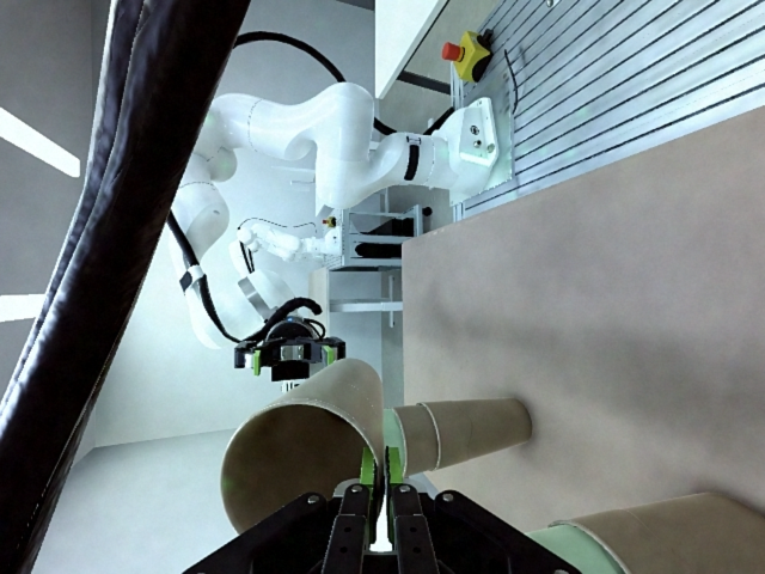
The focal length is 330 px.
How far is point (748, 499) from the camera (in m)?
0.26
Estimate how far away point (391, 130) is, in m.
0.77
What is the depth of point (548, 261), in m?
0.45
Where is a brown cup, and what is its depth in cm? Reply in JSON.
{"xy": [510, 421], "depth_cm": 46.4}
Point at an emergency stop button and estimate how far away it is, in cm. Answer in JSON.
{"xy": [481, 53], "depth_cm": 74.7}
